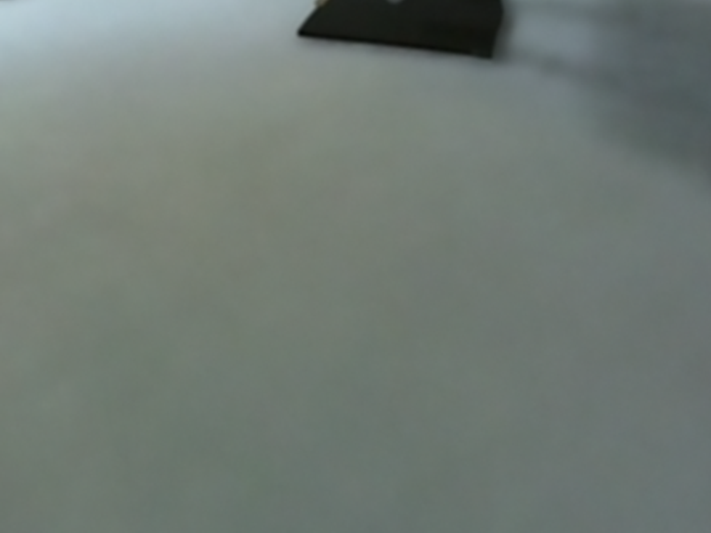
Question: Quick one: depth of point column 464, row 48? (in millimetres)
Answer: Point column 464, row 48 has a depth from the camera of 313 millimeters.

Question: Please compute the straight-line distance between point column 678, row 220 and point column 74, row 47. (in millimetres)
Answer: Measured in 3D, the distance from point column 678, row 220 to point column 74, row 47 is 310 millimeters.

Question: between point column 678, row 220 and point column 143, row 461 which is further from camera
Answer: Looking at point column 678, row 220 and point column 143, row 461, the one further back is point column 678, row 220.

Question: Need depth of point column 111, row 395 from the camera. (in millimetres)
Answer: The camera sees point column 111, row 395 at a depth of 171 millimeters.

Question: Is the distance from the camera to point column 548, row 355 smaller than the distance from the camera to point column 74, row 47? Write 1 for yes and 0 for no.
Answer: 1

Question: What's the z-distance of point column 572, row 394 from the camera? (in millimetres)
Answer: Looking through the camera, point column 572, row 394 is about 169 millimeters away.

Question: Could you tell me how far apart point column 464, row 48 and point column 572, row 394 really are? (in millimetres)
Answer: The straight-line distance between point column 464, row 48 and point column 572, row 394 is 194 millimeters.

